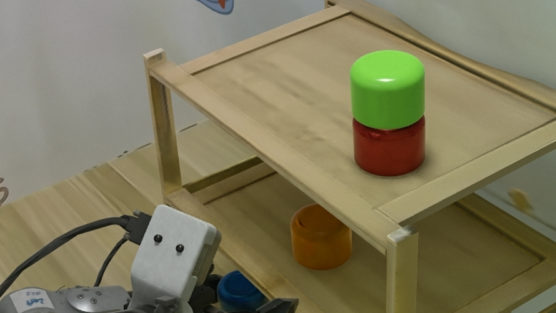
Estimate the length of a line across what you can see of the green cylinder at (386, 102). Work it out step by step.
Real span ≈ 5.1 cm
Edges: (351, 104), (424, 101)
Span in pixels = √((424 − 351)² + (104 − 101)²) = 73 px
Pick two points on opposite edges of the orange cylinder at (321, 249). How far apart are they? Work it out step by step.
Real span ≈ 5.1 cm
Edges: (292, 250), (352, 248)
Span in pixels = √((352 − 292)² + (250 − 248)²) = 60 px
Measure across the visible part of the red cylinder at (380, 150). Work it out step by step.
Real span ≈ 5.1 cm
Edges: (353, 151), (425, 150)
Span in pixels = √((425 − 353)² + (151 − 150)²) = 72 px
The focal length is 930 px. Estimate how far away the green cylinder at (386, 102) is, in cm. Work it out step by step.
Distance from the camera = focal length × real span ÷ span in pixels = 930 × 5.1 ÷ 73 = 65.0 cm
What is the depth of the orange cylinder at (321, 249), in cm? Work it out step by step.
Distance from the camera = focal length × real span ÷ span in pixels = 930 × 5.1 ÷ 60 = 79.0 cm
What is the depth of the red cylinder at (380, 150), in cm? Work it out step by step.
Distance from the camera = focal length × real span ÷ span in pixels = 930 × 5.1 ÷ 72 = 65.9 cm
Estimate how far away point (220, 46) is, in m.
1.234
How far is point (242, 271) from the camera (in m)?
0.806
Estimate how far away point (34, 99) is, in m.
1.167
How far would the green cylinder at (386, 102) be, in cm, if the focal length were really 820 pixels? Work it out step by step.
Distance from the camera = focal length × real span ÷ span in pixels = 820 × 5.1 ÷ 73 = 57.3 cm
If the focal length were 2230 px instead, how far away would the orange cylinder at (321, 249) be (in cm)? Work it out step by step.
Distance from the camera = focal length × real span ÷ span in pixels = 2230 × 5.1 ÷ 60 = 189.6 cm
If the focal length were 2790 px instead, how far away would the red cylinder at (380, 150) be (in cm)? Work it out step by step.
Distance from the camera = focal length × real span ÷ span in pixels = 2790 × 5.1 ÷ 72 = 197.6 cm
